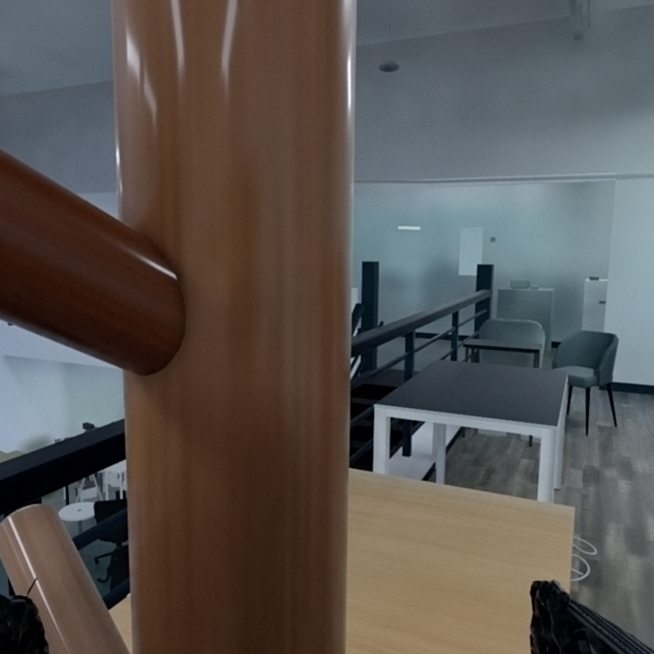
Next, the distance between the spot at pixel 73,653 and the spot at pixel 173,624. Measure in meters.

That's roughly 0.071 m.

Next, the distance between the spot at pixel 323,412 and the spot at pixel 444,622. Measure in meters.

That's roughly 1.184 m.

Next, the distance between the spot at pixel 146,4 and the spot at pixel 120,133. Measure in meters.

That's roughly 0.015 m.

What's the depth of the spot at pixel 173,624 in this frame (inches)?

About 3.0 in.

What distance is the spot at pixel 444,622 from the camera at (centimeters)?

Its depth is about 110.6 cm.

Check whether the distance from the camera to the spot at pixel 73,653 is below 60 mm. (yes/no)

no

